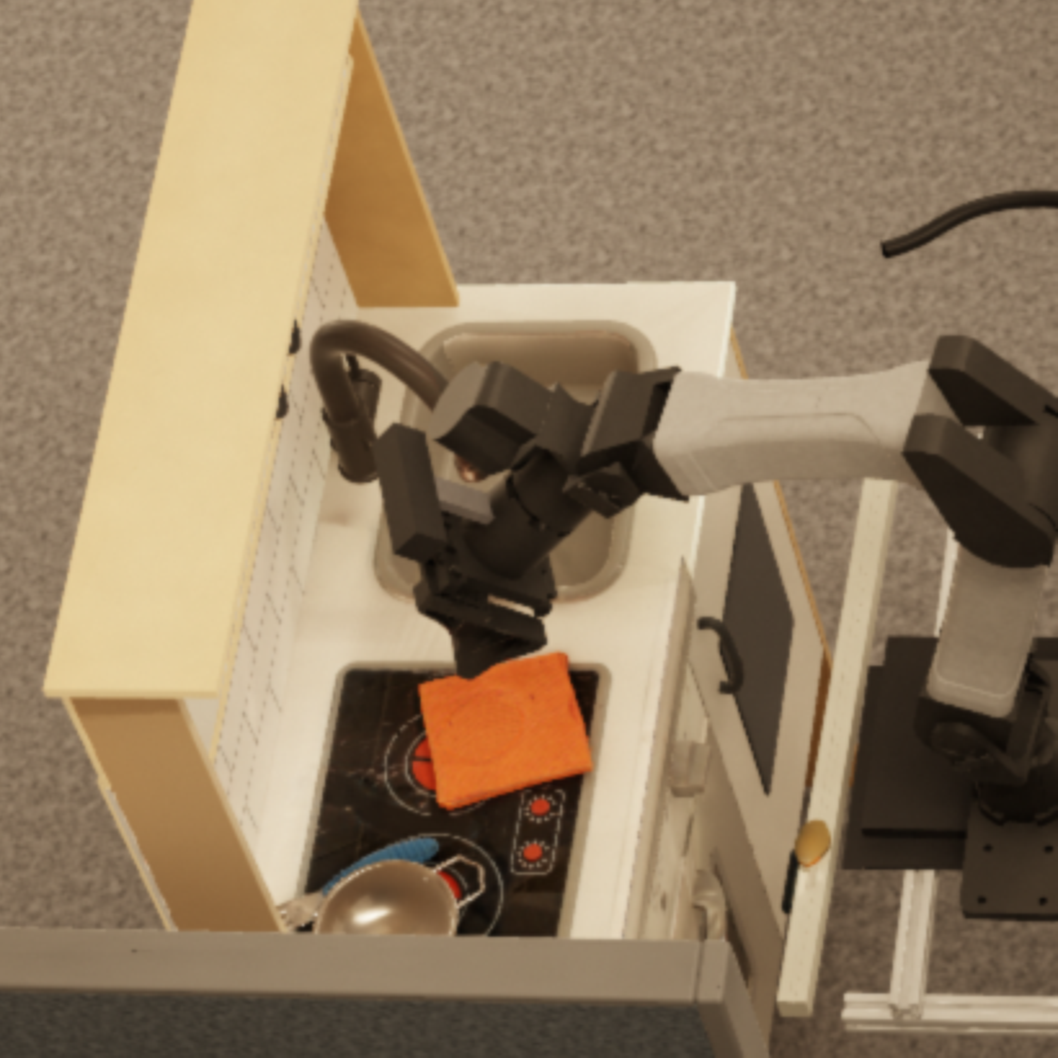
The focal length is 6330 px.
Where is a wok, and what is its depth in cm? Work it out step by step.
Location: (367, 888)
Endpoints: (325, 896), (477, 896)
Size in the image = 477 - 325 = 152 px
Real size ≈ 10.6 cm
Distance from the camera = focal length × real size / size in the image = 6330 × 10.6 / 152 = 441.4 cm
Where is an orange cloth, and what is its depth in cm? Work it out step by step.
Location: (525, 708)
Endpoints: (431, 747), (580, 710)
Size in the image = √((580 - 431)² + (747 - 710)²) = 154 px
Real size ≈ 10.6 cm
Distance from the camera = focal length × real size / size in the image = 6330 × 10.6 / 154 = 435.7 cm
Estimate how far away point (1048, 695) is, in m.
4.147
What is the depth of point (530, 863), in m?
4.291
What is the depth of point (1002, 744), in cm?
409.6
